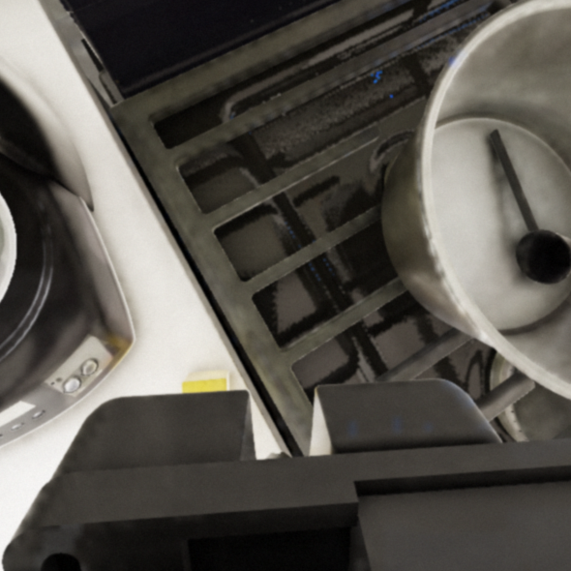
Question: fingertips to the dark coffee scoop at <554, 260>, forward component along the gripper's axis only?
Answer: 116 mm

Question: What left/right and up/down correction puts the dark coffee scoop at <554, 260> dead ahead of the jaws?
Answer: 195 mm right, then 31 mm up

Question: In this image, is pixel <288, 400> less than 40 mm from the tips of the fingers? Return a boolean.
Answer: False

